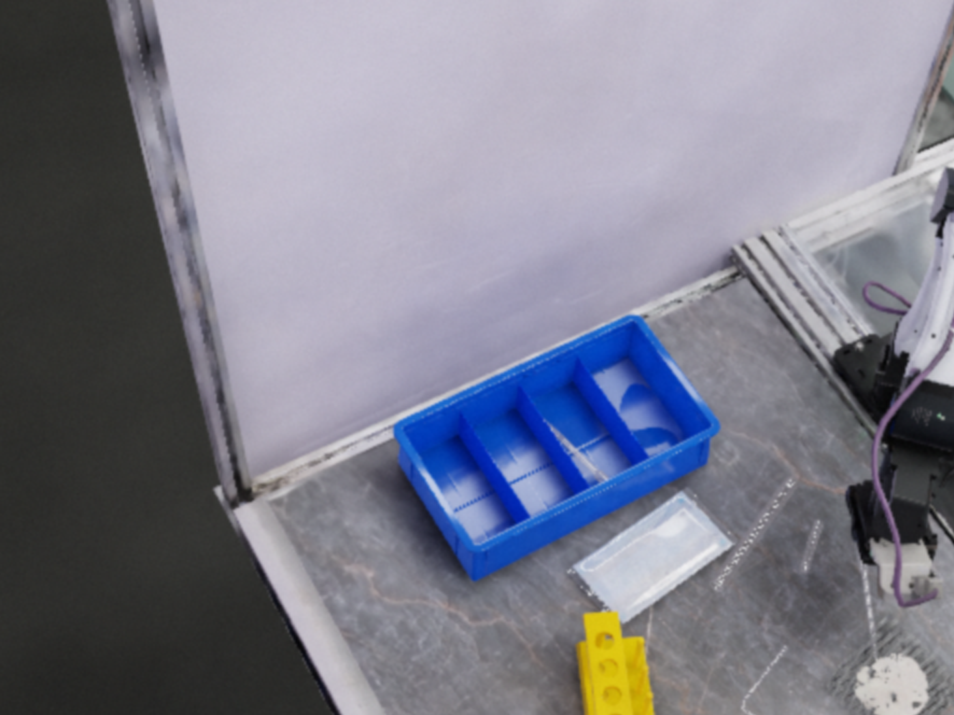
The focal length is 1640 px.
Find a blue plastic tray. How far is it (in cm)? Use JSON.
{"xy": [658, 430], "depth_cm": 205.3}
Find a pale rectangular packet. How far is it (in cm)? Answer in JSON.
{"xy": [682, 547], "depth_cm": 196.3}
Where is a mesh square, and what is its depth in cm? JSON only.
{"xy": [900, 686], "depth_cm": 189.7}
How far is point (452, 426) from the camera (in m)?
2.000
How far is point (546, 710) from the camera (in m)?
1.846
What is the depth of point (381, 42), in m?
1.538
